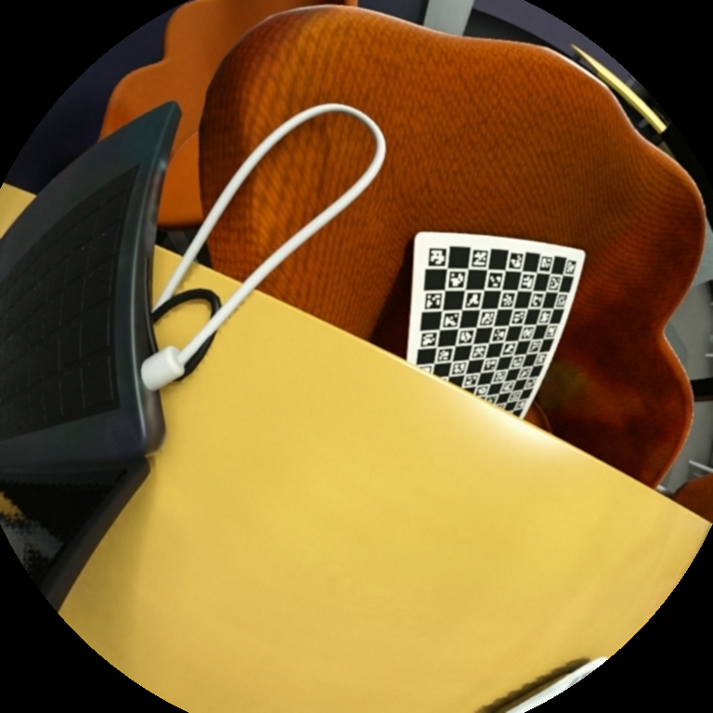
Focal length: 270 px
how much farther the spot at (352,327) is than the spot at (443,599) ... 17.2cm
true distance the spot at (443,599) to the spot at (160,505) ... 11.6cm
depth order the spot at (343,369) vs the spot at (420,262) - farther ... the spot at (420,262)
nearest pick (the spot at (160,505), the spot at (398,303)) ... the spot at (160,505)
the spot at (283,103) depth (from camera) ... 7.0cm
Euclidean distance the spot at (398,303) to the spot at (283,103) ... 20.7cm
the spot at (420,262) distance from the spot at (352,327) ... 8.4cm
